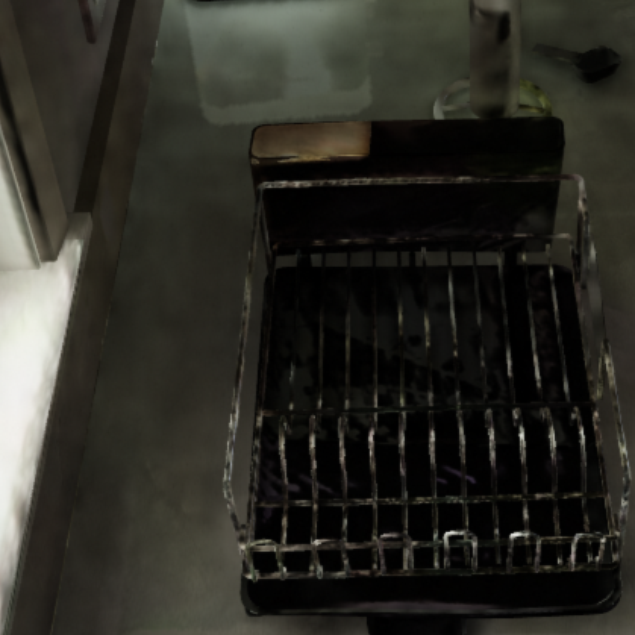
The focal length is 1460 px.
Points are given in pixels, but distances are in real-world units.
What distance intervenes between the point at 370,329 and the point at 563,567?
1.174 feet

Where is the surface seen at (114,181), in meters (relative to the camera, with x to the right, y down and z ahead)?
(-0.213, -0.144, 1.589)

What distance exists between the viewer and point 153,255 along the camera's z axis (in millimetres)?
1590

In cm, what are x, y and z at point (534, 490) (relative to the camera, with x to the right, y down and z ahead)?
(18.9, 15.1, 125.7)

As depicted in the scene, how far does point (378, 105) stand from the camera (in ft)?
5.765

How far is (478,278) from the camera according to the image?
145.1cm

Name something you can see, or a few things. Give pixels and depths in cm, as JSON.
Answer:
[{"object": "dark rectangular container", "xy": [434, 141], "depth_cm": 142.8}, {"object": "dish rack", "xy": [443, 388], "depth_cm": 134.7}]

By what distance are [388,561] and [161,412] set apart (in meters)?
0.317

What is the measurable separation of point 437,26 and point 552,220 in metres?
0.522

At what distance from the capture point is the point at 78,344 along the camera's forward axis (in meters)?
1.394

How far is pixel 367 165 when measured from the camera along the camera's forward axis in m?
1.385

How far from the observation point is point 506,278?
1449mm

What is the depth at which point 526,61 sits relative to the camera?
5.917 feet

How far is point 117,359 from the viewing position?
1.480 metres
